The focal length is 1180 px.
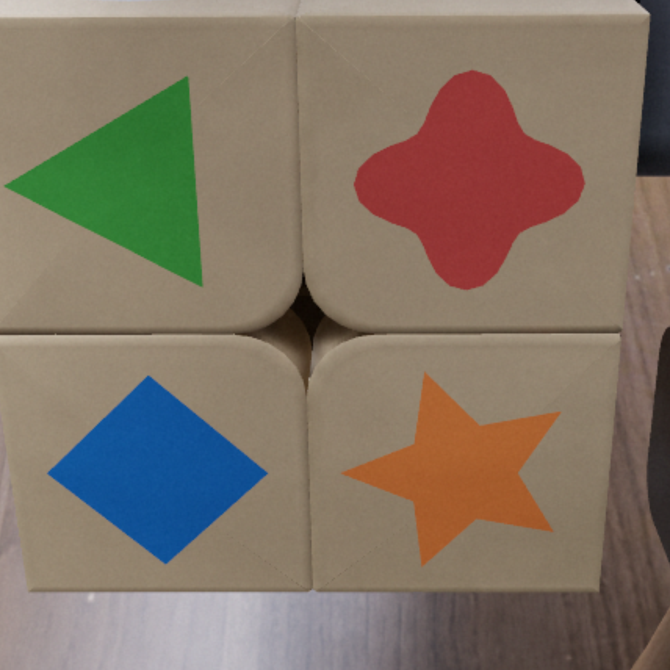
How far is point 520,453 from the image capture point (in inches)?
3.74

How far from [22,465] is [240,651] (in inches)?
11.48

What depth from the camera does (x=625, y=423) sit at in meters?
0.42

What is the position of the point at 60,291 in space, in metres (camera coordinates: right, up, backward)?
(-0.021, 0.003, -0.090)

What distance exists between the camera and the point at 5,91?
0.08 meters

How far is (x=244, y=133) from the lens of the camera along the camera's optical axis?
84mm

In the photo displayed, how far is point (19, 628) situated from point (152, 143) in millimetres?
327

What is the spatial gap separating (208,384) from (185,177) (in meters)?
0.02

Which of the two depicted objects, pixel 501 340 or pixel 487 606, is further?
pixel 487 606

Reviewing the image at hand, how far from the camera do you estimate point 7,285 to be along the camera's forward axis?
90mm

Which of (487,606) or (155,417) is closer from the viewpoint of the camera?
(155,417)

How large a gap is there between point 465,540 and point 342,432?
15 mm

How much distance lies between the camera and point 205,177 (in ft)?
0.28

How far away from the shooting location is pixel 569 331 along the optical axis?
0.09 meters

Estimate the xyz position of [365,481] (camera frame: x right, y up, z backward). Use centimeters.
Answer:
(0.2, -1.2, -9.7)

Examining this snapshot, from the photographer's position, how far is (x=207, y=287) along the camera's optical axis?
0.09 m

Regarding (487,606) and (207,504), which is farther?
(487,606)
